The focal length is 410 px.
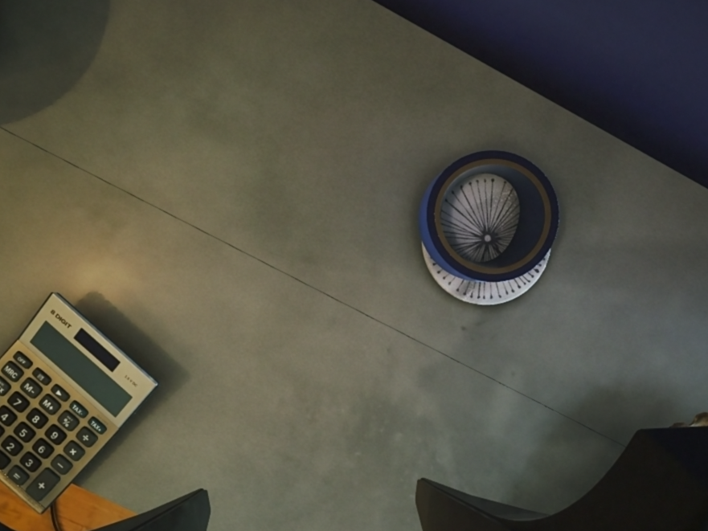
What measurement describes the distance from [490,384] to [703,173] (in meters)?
0.285

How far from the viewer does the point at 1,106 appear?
30.9 cm

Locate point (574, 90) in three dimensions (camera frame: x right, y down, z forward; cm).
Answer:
(18.9, -15.0, 37.1)

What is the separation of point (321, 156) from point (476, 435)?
0.258 meters

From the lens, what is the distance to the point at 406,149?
0.337 meters

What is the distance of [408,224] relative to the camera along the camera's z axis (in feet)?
1.101

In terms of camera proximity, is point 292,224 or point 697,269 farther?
point 697,269

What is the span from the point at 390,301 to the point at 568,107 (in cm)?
24.9

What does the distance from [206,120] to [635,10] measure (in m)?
0.300

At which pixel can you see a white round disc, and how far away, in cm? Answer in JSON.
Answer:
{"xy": [480, 202], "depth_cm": 33.3}

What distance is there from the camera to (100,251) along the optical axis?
314 millimetres

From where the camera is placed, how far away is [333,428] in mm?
327

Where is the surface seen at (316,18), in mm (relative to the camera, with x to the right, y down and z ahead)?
(-30, -192, 332)

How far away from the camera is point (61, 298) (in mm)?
284

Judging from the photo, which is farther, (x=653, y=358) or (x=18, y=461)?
(x=653, y=358)

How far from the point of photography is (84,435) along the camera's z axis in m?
0.292

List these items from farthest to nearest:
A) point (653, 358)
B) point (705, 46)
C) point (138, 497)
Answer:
point (653, 358)
point (138, 497)
point (705, 46)

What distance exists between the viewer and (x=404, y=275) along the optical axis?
1.098ft

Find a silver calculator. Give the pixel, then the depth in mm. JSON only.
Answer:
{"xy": [51, 418], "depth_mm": 292}
